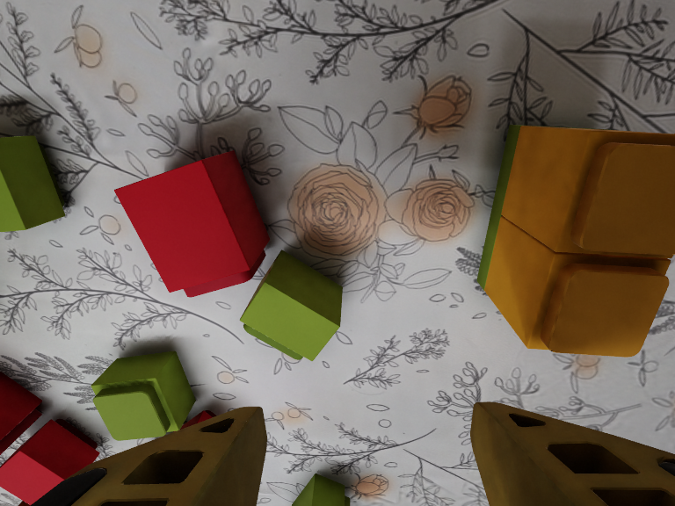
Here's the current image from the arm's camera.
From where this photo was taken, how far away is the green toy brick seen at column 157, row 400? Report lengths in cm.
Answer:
15.9
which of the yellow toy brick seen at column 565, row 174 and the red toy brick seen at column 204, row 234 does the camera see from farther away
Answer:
red toy brick
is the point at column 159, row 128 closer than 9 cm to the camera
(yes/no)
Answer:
No.
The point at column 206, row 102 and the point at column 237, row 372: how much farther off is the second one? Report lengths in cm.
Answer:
4.5
